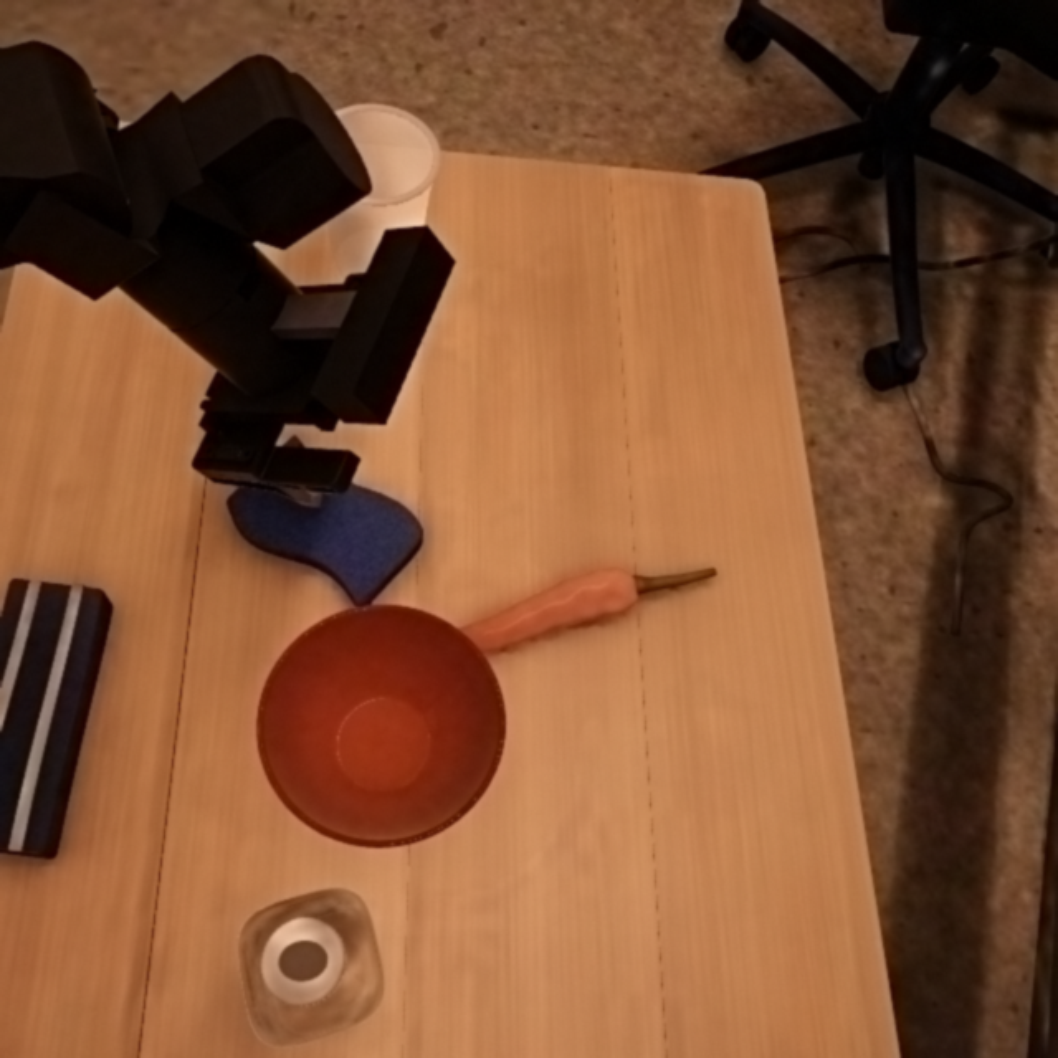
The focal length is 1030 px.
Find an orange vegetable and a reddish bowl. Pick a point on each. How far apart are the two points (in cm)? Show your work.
Orange vegetable: pixel (620, 584), depth ≈ 70.0 cm
Reddish bowl: pixel (387, 693), depth ≈ 66.4 cm
Difference across the image ≈ 16.8 cm
Depth difference = 70.0 - 66.4 = 3.6 cm
Distance = √(difference across the image² + depth difference²) = √(16.8² + 3.6²) = 17.2 cm
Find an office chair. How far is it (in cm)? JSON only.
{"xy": [888, 142], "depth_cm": 138.3}
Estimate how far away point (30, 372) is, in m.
0.734
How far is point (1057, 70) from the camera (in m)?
1.026
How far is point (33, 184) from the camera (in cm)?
36.9
